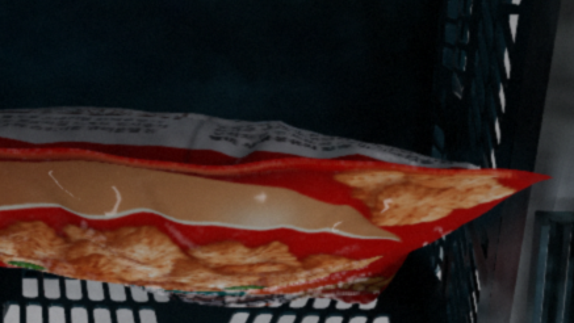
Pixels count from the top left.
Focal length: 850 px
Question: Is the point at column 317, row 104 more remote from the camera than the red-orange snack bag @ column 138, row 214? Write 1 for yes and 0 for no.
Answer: 1

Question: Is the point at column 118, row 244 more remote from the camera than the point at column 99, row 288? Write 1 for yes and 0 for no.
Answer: 0

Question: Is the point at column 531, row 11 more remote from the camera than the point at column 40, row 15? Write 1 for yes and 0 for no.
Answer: 0

